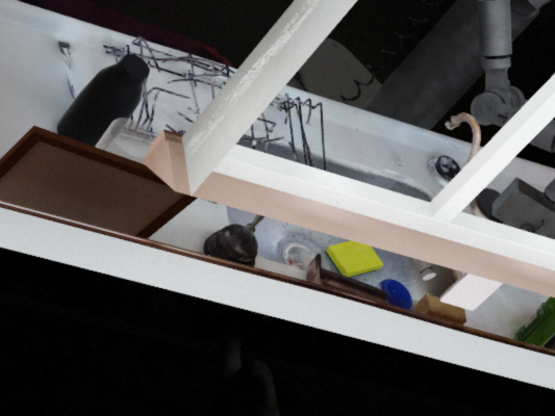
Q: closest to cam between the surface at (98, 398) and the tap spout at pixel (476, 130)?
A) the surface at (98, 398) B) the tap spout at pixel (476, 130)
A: B
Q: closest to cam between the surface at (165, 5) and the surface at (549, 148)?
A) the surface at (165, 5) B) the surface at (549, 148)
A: B
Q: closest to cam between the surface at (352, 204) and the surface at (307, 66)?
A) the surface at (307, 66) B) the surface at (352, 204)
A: B
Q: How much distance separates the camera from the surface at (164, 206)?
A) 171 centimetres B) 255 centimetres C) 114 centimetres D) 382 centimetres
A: D
